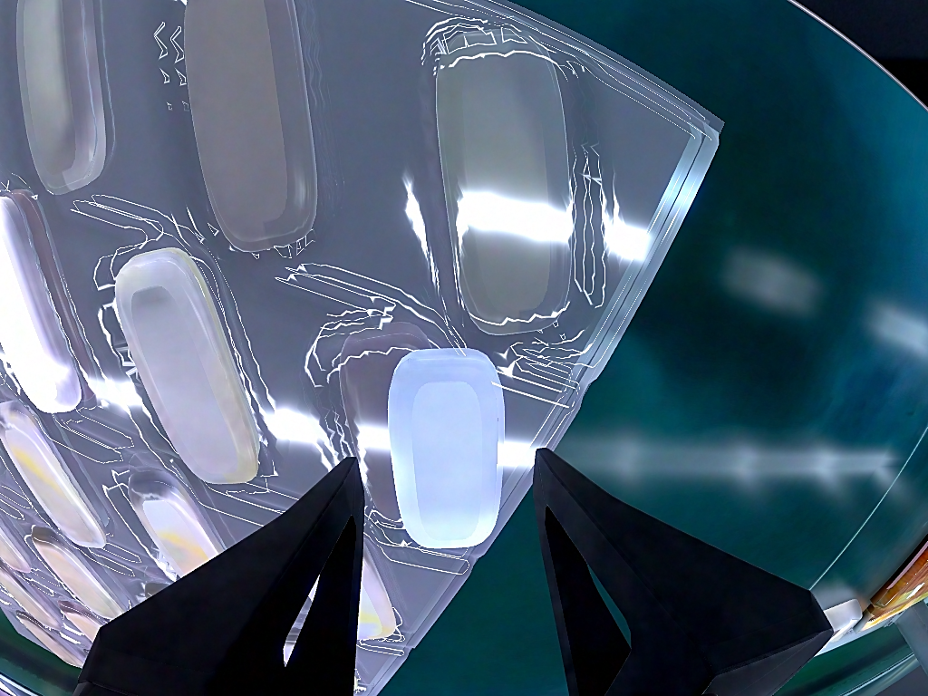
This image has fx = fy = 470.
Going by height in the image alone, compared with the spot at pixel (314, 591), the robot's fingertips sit higher.
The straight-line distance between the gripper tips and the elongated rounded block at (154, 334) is 81 mm.
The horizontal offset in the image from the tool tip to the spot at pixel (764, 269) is 100 mm to the right.
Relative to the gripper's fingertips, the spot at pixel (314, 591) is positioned 49 mm to the left, 65 mm down and 7 mm forward.
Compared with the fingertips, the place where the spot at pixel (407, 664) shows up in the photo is lower.
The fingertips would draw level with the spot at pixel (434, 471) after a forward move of 7 mm.
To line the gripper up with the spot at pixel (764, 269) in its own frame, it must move 44 mm up.
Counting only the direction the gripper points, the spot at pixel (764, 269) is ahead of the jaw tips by 29 mm.
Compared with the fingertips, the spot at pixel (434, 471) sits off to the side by 3 mm to the left.
